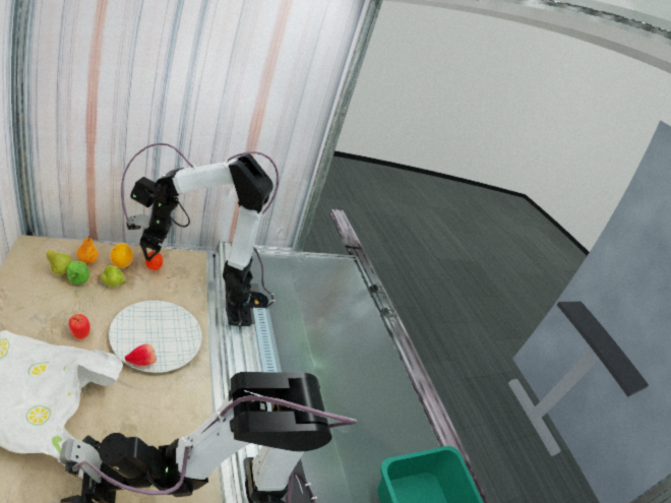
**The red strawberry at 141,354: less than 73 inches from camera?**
yes

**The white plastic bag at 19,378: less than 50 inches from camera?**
yes

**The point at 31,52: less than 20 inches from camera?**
no

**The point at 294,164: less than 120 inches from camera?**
yes

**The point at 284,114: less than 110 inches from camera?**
yes

